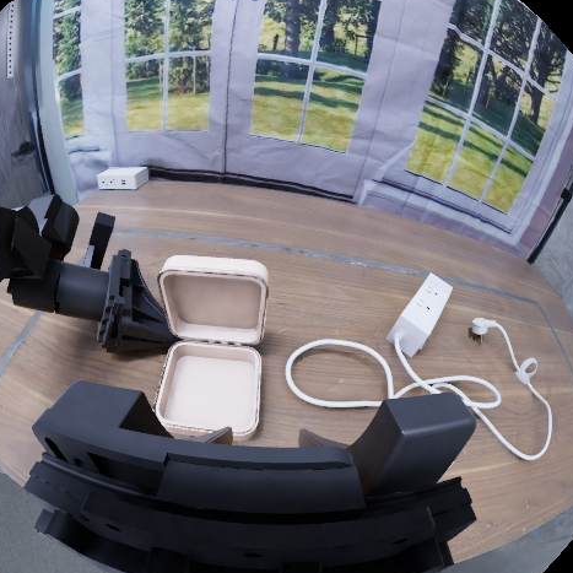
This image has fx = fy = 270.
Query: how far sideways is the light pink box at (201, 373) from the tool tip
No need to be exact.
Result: left: 7 cm
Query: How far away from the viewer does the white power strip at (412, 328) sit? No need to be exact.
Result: 30 cm
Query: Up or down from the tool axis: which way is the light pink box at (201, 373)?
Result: down
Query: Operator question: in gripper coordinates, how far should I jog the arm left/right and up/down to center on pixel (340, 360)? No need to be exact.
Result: right: 9 cm / down: 6 cm
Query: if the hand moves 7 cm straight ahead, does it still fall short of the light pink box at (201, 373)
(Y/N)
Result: Y
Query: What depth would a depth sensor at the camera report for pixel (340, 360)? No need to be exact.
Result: 31 cm
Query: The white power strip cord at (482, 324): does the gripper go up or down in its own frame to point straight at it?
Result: down
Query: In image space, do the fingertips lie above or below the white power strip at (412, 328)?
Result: below
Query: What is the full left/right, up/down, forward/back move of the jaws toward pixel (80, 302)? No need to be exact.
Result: left: 19 cm / up: 4 cm / forward: 10 cm
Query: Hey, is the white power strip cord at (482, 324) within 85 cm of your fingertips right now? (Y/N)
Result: Y
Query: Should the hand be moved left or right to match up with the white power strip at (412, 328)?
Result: right
